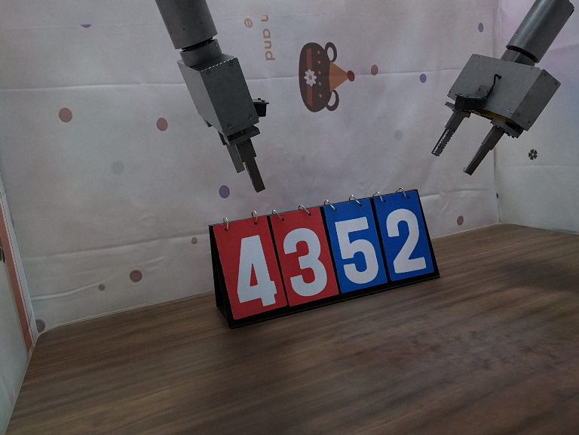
Determine whether the spot at 231,136 is positioned farther from the camera than the spot at 309,248.
A: Yes
B: No
Answer: B
Kindly provide the distance between the spot at 556,385 and the flip scoreboard at 394,251.
A: 34 cm
B: 20 cm
Answer: A
Which is the more faraway one, the spot at 556,385 or the spot at 370,248?
A: the spot at 556,385
B: the spot at 370,248
Answer: B
Camera-to-flip scoreboard at 394,251 range?
A: 75 cm
B: 16 cm
C: 35 cm
D: 8 cm
Answer: A
The spot at 470,421 vs the spot at 568,368: is the first one farther from the camera?
A: Yes
B: No
Answer: B
depth of the spot at 437,294
A: 70 cm
B: 18 cm
C: 36 cm
D: 137 cm
Answer: A
what is distance between the spot at 370,248 and the spot at 309,248
A: 37 cm
B: 20 cm
C: 70 cm
D: 10 cm
Answer: D
